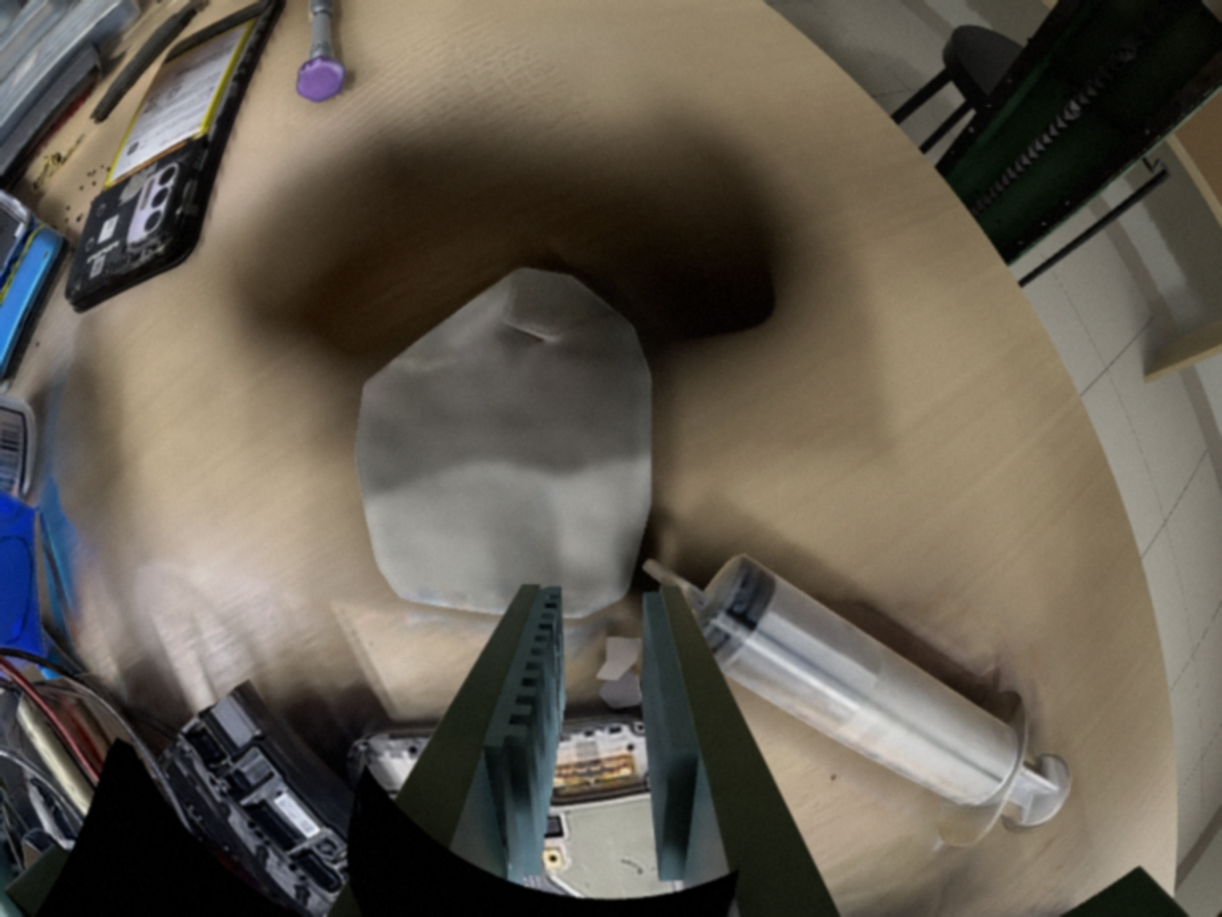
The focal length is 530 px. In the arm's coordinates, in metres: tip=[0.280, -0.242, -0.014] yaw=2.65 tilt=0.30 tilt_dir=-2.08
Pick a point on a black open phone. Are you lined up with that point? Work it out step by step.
Black open phone: pixel (193, 78)
Spot straight below the gripper: (601, 634)
Error right in the image ≈ -0.177 m
Error up in the image ≈ 0.202 m
Image right, in the arm's axes = (cos(yaw), sin(yaw)) = (cos(2.65), sin(2.65)) = (-0.882, 0.472)
Image up, in the arm's axes = (-sin(yaw), cos(yaw)) = (-0.472, -0.882)
Move = error right * image right + error up * image up = -0.177 * (-0.882, 0.472) + 0.202 * (-0.472, -0.882) = (0.061, -0.262) m
New position = tip + move = (0.280, -0.242) + (0.061, -0.262) = (0.341, -0.504) m
Distance to move = sqrt(0.061^2 + (-0.262)^2) = 0.269 m
Lined up (within 0.02 m)? 0.269 >= 0.02, so no
